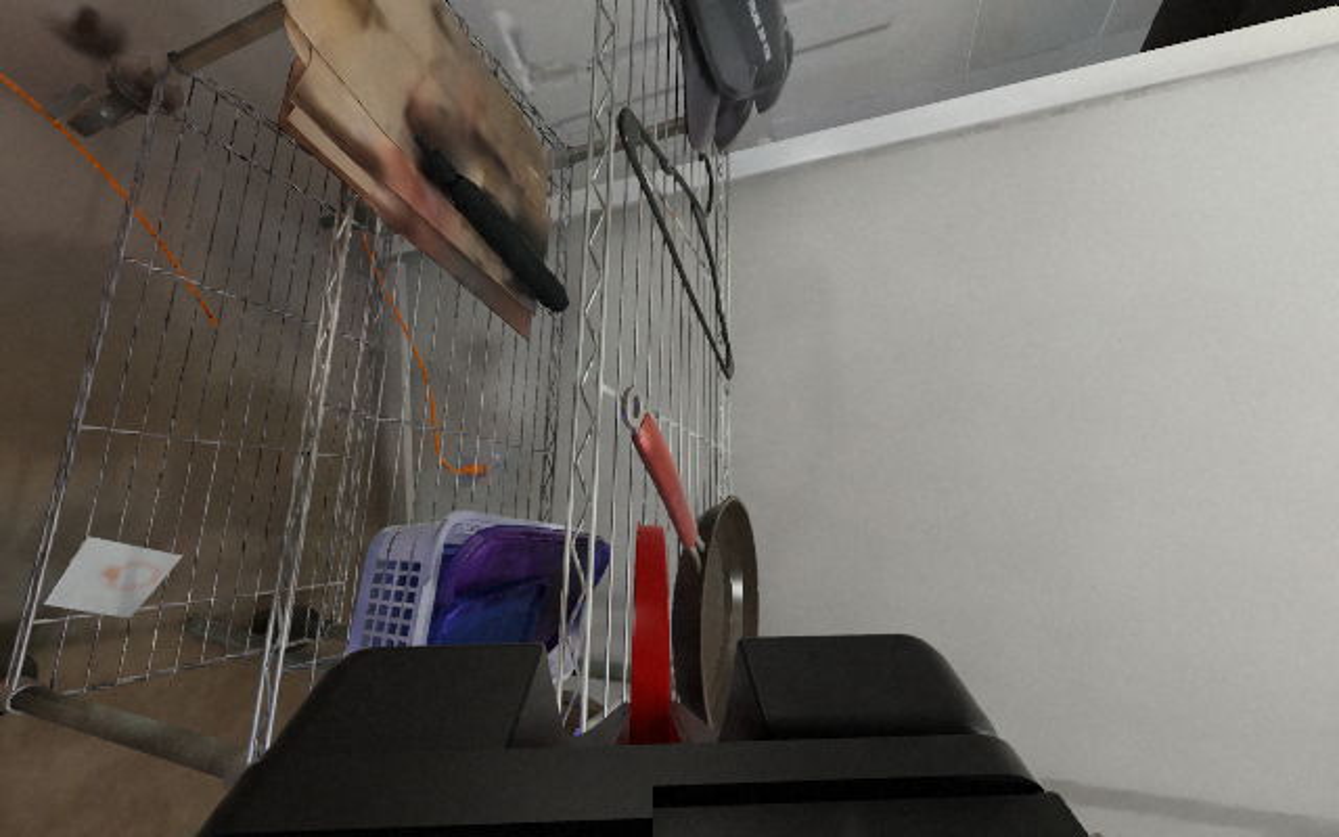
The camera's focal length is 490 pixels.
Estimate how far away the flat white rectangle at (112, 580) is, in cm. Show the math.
Actual size ≈ 9.3 cm
Endpoints: (105, 615), (120, 542)
Size in the image = √((120 − 105)² + (615 − 542)²) = 75 px
Depth = focal length × actual size / size in the image = 490 × 9.3 / 75 = 60.8 cm
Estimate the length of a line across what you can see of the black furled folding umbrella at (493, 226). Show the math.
Actual size ≈ 29.6 cm
Endpoints: (416, 136), (564, 309)
Size in the image = √((564 − 416)² + (309 − 136)²) = 228 px
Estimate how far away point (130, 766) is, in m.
0.82
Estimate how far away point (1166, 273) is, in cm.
77.0
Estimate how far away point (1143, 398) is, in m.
0.78
